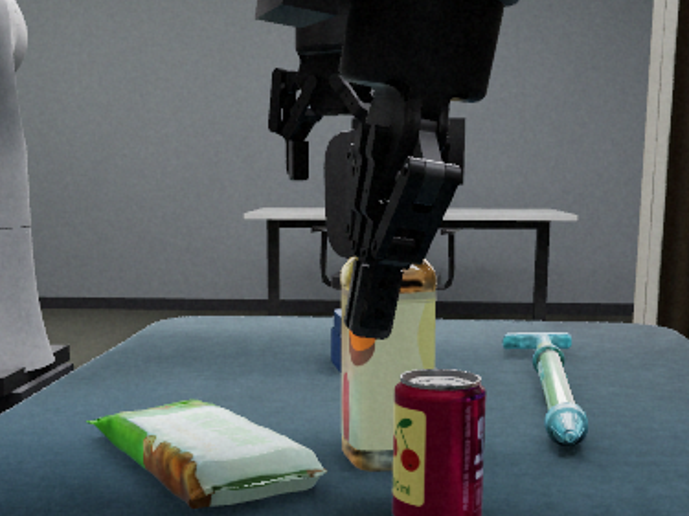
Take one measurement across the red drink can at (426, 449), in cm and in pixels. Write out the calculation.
True span ≈ 5.1 cm
Edge pixels: (393, 449), (483, 450)
Apparent span = √((483 - 393)² + (450 - 449)²) = 90 px
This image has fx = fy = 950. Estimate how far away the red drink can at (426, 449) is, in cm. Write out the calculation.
Depth = focal length × true span / apparent span = 950 × 5.1 / 90 = 53.8 cm
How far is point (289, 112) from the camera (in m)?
0.92
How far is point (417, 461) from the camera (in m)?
0.54
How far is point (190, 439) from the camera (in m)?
0.63
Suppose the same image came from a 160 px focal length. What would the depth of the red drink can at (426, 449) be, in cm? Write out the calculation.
Depth = focal length × true span / apparent span = 160 × 5.1 / 90 = 9.1 cm
